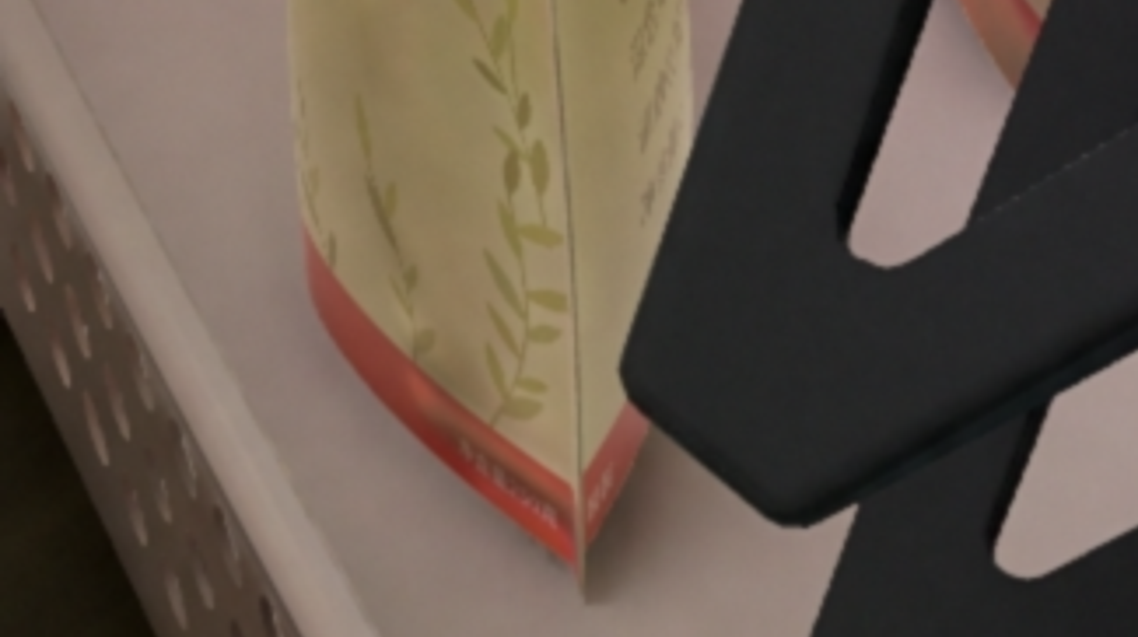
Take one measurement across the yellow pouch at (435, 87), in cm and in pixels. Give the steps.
True size: about 4.9 cm
Endpoints: (291, 87), (689, 87)
Size in the image = 689 - 291 = 398 px
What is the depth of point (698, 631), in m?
0.583
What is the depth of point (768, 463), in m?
0.296
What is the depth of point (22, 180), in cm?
57.3
